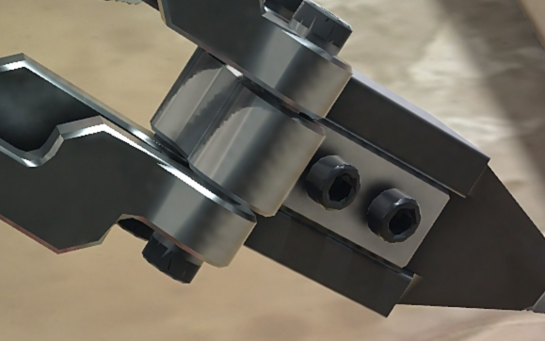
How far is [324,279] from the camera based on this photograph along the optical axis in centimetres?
35.1

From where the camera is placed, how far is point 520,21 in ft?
2.87

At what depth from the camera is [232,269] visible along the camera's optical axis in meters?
0.74

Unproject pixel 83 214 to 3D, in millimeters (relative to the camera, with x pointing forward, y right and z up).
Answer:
(323, -18, -4)

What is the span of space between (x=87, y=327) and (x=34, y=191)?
394 millimetres

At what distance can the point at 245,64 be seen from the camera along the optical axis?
12.70 inches

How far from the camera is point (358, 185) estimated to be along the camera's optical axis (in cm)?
34.3

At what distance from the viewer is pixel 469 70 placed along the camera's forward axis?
2.769 ft

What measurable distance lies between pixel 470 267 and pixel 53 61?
47.9 cm

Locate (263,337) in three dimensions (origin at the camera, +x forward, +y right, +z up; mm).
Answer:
(712, -2, -35)

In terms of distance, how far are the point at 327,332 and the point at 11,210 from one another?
0.40m

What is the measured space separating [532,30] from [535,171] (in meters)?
0.09

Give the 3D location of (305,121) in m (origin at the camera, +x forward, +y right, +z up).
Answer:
(0.324, 0.003, 0.005)

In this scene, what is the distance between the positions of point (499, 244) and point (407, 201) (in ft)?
0.10

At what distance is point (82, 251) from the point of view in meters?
0.75

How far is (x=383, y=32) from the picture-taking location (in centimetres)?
86.5

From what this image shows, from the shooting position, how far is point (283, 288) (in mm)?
733

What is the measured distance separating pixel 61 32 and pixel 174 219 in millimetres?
542
